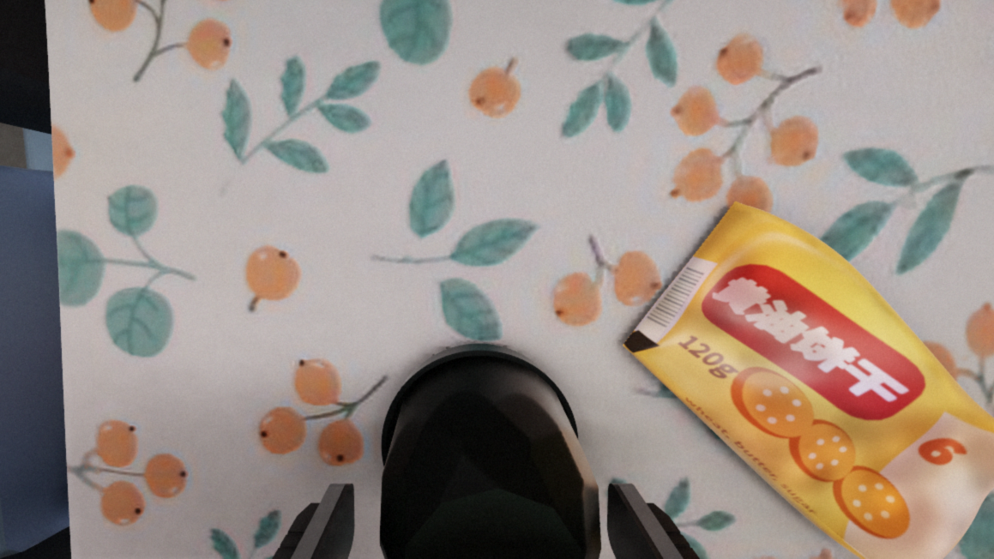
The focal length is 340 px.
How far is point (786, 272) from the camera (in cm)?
13.5
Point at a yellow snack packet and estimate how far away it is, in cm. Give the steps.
Location: (746, 297)
Edge pixels: (689, 259), (969, 526)
Size in pixels = sqrt((969 - 689)**2 + (526 - 259)**2) = 387 px
True size ~ 15.3 cm
Depth = focal length * true size / size in pixels = 340 * 15.3 / 387 = 13.4 cm
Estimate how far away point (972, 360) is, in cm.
15.8
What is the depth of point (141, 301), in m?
0.156
